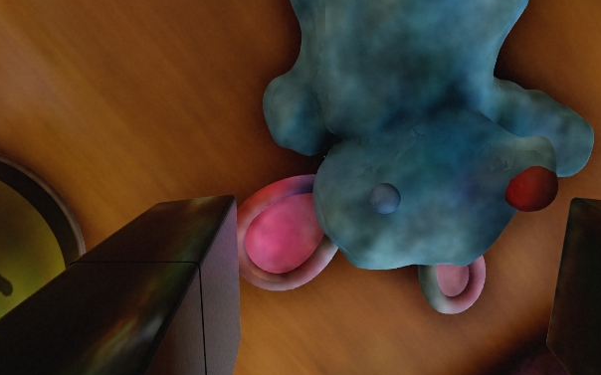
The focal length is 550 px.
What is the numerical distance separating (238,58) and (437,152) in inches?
1.62

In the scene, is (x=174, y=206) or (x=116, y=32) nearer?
(x=174, y=206)

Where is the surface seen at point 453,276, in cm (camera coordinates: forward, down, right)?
(10.5, 1.7, 2.9)

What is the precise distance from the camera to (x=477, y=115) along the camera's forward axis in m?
0.082

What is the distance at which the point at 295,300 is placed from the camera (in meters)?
0.114

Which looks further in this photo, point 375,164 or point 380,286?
point 380,286

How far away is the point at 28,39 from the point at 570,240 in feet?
0.314

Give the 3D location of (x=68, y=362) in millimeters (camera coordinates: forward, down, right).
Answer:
(38, 12, -16)

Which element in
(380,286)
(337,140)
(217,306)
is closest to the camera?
(217,306)

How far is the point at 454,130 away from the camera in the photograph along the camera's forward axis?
0.259 feet

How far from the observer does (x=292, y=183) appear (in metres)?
0.095

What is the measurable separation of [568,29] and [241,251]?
7.0 cm

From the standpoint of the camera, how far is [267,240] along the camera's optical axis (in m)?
0.099

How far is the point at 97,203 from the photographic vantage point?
0.350ft

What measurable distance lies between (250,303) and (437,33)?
6.7 centimetres

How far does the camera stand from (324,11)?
0.247 ft

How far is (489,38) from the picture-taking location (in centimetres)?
7.5

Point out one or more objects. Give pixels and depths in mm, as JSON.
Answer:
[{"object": "blue stuffed toy", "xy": [421, 145], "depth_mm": 78}]
